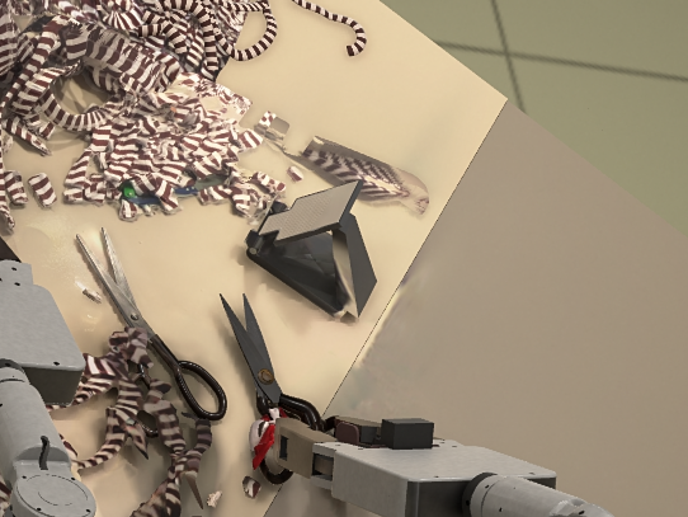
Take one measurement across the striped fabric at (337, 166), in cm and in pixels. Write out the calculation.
Real span ≈ 18.5 cm
Edge pixels: (264, 136), (427, 204)
Span in pixels = √((427 - 264)² + (204 - 136)²) = 177 px
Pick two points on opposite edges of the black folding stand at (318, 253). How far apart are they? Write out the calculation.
Real span ≈ 10.7 cm
Edge pixels: (254, 262), (365, 247)
Span in pixels = √((365 - 254)² + (262 - 247)²) = 112 px
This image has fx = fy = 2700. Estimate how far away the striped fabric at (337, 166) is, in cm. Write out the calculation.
Depth = focal length · real span / span in pixels = 2700 · 18.5 / 177 = 282.2 cm
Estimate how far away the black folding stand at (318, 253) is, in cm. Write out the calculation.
Depth = focal length · real span / span in pixels = 2700 · 10.7 / 112 = 257.9 cm
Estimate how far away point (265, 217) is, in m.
2.609
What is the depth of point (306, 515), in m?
2.465
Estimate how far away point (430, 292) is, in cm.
267.5
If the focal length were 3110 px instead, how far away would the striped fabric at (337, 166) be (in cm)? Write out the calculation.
Depth = focal length · real span / span in pixels = 3110 · 18.5 / 177 = 325.1 cm
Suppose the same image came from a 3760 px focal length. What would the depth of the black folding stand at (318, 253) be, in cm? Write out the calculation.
Depth = focal length · real span / span in pixels = 3760 · 10.7 / 112 = 359.2 cm
